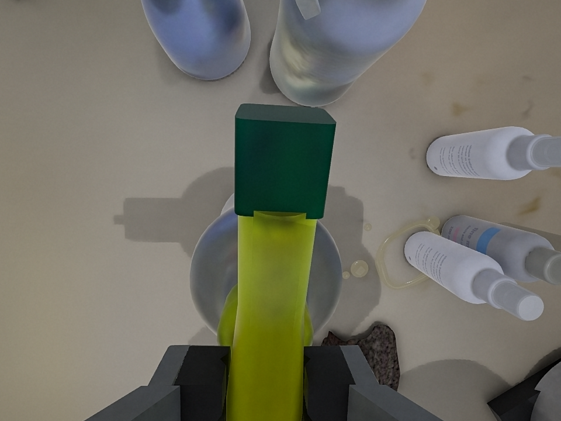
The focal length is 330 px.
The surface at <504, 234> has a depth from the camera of 9.8 inches.
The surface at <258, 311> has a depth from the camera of 2.2 inches.
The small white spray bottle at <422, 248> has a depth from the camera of 11.4 inches.
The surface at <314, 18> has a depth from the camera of 6.1 inches.
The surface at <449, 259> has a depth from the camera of 9.9 inches.
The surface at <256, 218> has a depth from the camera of 1.9 inches.
